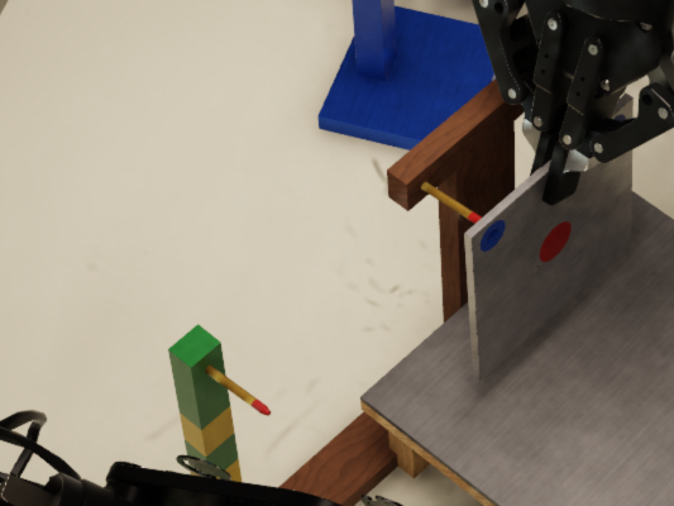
**Question:** Can you measure the spot at pixel x=629, y=135 to the silver plate at x=522, y=268? Answer in a sentence.
**Answer:** A straight line from the spot at pixel x=629, y=135 to the silver plate at x=522, y=268 would be 0.1 m long.

**Question:** What's the distance to the silver plate at x=522, y=268 from the camera position? Answer in a sentence.
**Answer:** The z-distance from the camera to the silver plate at x=522, y=268 is 1.4 m.

**Question:** Which is closer to the camera if you compare the spot at pixel x=46, y=248 and the spot at pixel x=225, y=394? Answer in a sentence.
**Answer:** Between the spot at pixel x=46, y=248 and the spot at pixel x=225, y=394, the lens is nearest to the spot at pixel x=225, y=394.

**Question:** How far away from the viewer does the spot at pixel x=335, y=481 sit? Answer in a sentence.
**Answer:** The range from the camera to the spot at pixel x=335, y=481 is 1.5 m.

**Question:** How far back from the lens is the spot at pixel x=629, y=135? Answer in a sentence.
**Answer:** From the lens, the spot at pixel x=629, y=135 is about 1.4 m away.

**Question:** Work out how far the spot at pixel x=49, y=426 is from the camera's viewpoint. Answer in a sentence.
**Answer:** The spot at pixel x=49, y=426 has a depth from the camera of 1.6 m.

**Question:** Camera distance of the spot at pixel x=47, y=399? Answer in a sentence.
**Answer:** The spot at pixel x=47, y=399 has a depth from the camera of 1.6 m.

**Question:** What's the 3D distance the spot at pixel x=47, y=399 to the spot at pixel x=225, y=394? Answer in a sentence.
**Answer:** The distance from the spot at pixel x=47, y=399 to the spot at pixel x=225, y=394 is 0.2 m.

